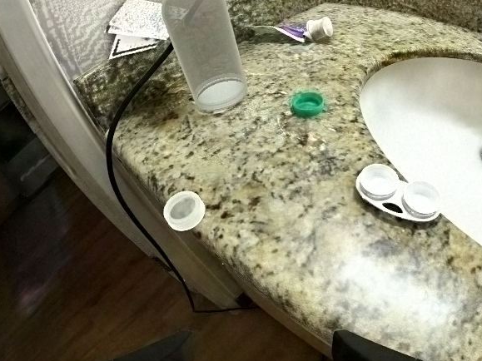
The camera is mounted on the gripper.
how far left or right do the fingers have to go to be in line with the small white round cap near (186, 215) Around 5.4 cm to the left.
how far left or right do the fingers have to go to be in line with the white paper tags Around 13.9 cm to the left.
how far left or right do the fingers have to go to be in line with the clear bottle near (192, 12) Around 6.1 cm to the left.
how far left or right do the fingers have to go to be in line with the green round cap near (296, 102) Around 3.4 cm to the right.
